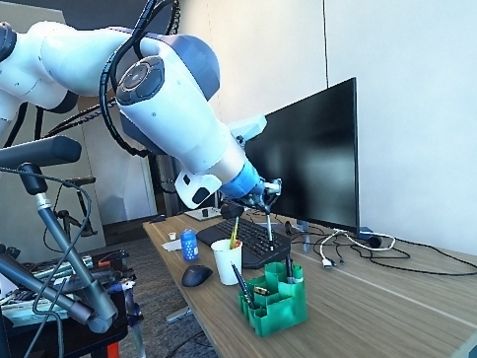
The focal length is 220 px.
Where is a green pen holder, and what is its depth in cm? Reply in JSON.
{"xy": [271, 310], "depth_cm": 42.4}
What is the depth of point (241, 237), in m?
0.877
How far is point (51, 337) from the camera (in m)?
0.486
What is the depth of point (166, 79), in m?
0.231
